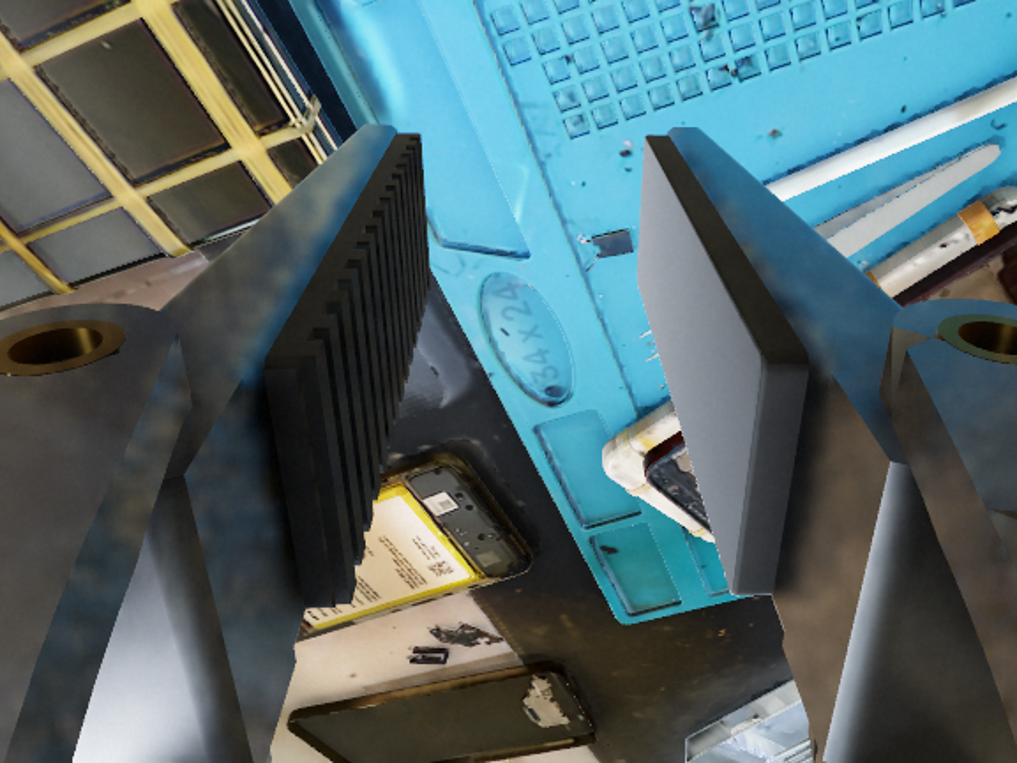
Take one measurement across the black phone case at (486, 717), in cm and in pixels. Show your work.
True size: about 14.4 cm
Edges: (318, 750), (582, 699)
Size in pixels = sqrt((582 - 318)^2 + (750 - 699)^2) = 269 px
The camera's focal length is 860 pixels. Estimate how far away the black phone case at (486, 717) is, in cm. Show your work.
Distance = focal length * true size / size in pixels = 860 * 14.4 / 269 = 46.0 cm
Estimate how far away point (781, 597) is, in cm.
6.2
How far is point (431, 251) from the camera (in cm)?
26.1
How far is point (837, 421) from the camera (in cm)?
5.0
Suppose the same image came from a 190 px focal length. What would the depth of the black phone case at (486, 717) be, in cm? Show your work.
Distance = focal length * true size / size in pixels = 190 * 14.4 / 269 = 10.2 cm
